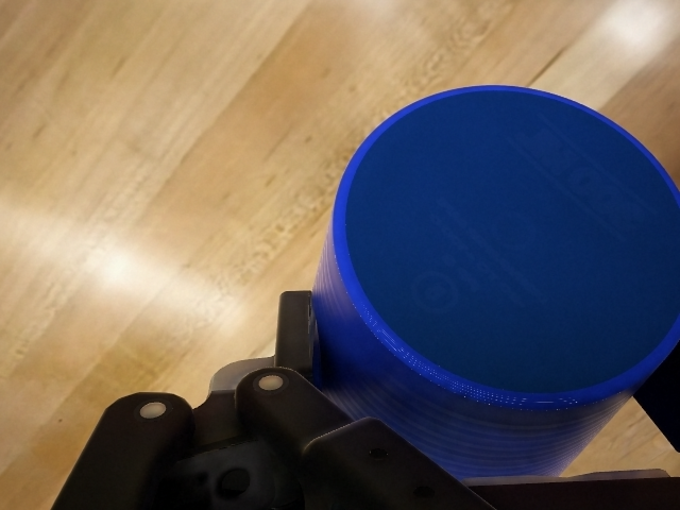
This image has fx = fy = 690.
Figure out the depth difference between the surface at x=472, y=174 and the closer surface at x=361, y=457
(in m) 0.034 m.
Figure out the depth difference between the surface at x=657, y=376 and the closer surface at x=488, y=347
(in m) 0.033 m.
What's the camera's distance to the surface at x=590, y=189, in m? 0.122 m.
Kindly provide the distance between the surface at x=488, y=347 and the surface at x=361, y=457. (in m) 0.029 m.
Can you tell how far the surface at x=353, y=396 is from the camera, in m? 0.133 m.
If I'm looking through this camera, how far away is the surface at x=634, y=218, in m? 0.119 m.
